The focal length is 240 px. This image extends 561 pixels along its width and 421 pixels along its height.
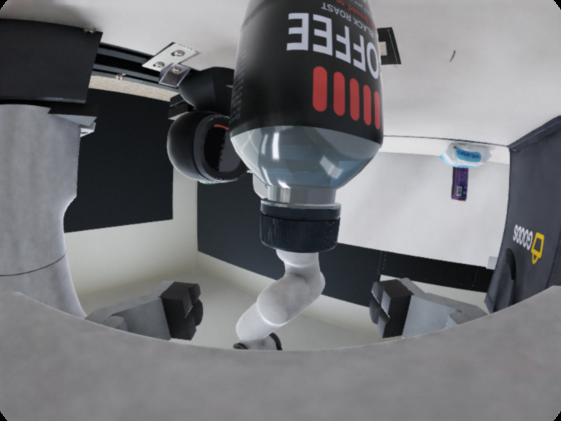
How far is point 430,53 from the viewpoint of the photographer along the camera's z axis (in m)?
0.161

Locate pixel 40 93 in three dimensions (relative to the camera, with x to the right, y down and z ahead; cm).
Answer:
(-19.0, -9.3, 10.2)

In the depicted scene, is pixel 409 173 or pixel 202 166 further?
pixel 409 173

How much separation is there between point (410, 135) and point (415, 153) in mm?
310

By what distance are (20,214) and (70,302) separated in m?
0.108

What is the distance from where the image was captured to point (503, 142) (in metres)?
0.366

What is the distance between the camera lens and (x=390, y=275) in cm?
117.1

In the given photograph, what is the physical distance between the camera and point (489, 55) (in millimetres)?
124

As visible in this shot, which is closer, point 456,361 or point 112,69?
point 456,361

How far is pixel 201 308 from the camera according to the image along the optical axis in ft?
0.289

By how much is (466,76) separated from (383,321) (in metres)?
0.275

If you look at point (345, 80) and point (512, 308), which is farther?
point (345, 80)

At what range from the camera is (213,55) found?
21.4 cm

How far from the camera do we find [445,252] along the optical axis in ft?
2.445

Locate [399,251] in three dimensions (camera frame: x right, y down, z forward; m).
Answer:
(0.474, 0.161, 0.853)

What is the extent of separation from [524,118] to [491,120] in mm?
65

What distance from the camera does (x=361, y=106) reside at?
0.082 m

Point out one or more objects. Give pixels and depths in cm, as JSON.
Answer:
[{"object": "coffee bottle", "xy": [302, 151], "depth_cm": 8.1}]
